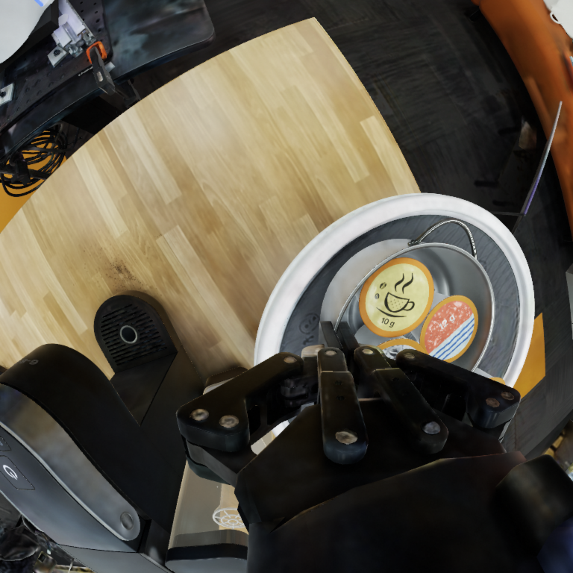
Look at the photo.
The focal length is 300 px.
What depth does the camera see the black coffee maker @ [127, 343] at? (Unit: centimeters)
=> Close to 38.8 centimeters.
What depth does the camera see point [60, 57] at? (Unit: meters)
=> About 0.268 meters from the camera.
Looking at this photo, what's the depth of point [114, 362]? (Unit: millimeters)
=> The depth is 393 millimeters.
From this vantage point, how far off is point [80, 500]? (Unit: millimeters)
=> It's 126 millimeters away.
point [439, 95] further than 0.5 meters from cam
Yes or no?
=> Yes.
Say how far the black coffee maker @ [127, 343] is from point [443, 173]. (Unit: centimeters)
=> About 133.1 centimeters.
